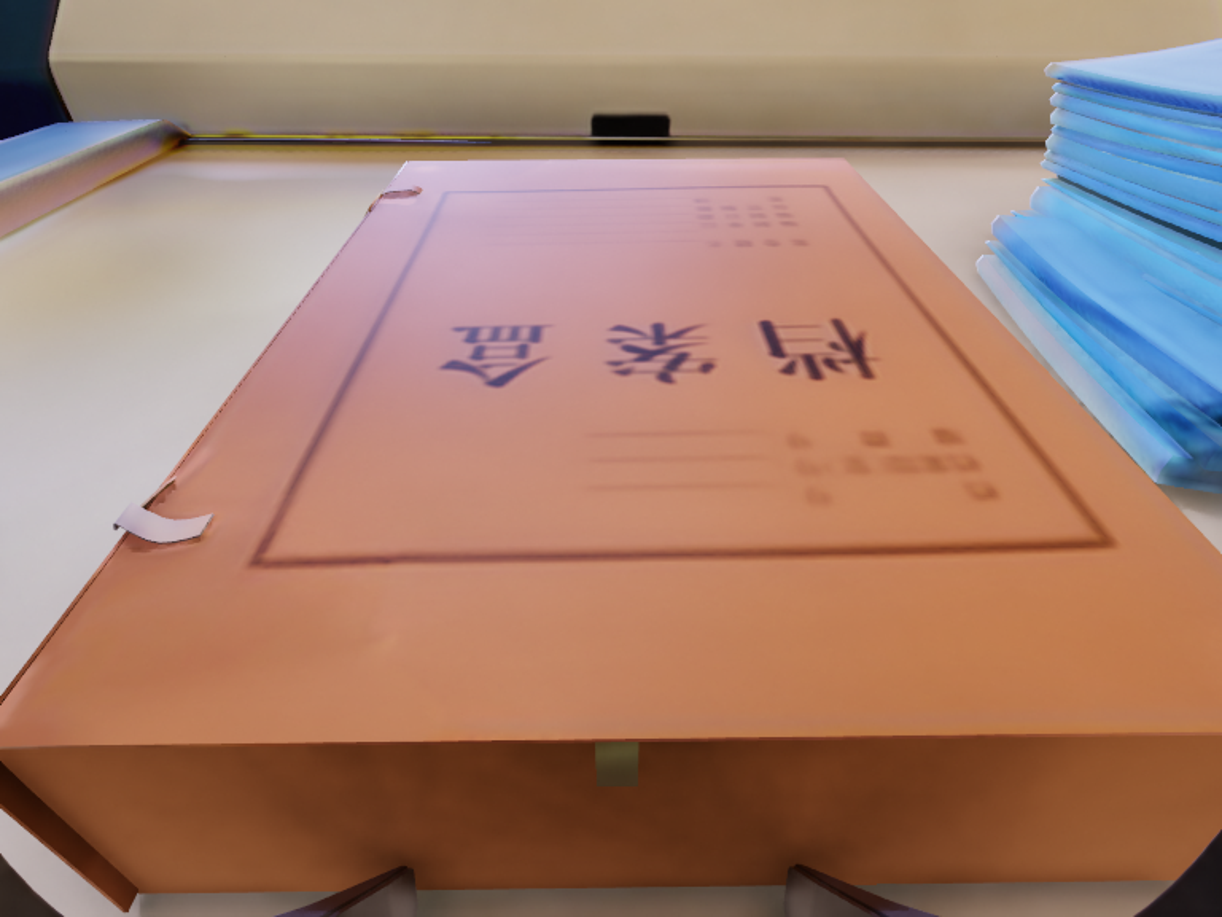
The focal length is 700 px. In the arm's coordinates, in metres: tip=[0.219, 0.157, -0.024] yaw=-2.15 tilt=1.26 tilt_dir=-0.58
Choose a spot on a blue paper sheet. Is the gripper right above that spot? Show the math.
Blue paper sheet: at (1175, 244)
Going straight down, the gripper lands at: (602, 898)
Gap right in the image ≈ 0.257 m
Gap up in the image ≈ 0.245 m
Image right, in the arm's axes = (cos(yaw), sin(yaw)) = (cos(-2.15), sin(-2.15)) = (-0.547, -0.837)
Image up, in the arm's axes = (-sin(yaw), cos(yaw)) = (0.837, -0.547)
Move = gap right * image right + gap up * image up = 0.257 * (-0.547, -0.837) + 0.245 * (0.837, -0.547) = (0.064, -0.349) m
Goal = tip + move = (0.219, 0.157) + (0.064, -0.349) = (0.283, -0.192) m
Distance to move = sqrt(0.064^2 + (-0.349)^2) = 0.355 m
Lined up (within 0.02 m)? 0.355 >= 0.02, so no
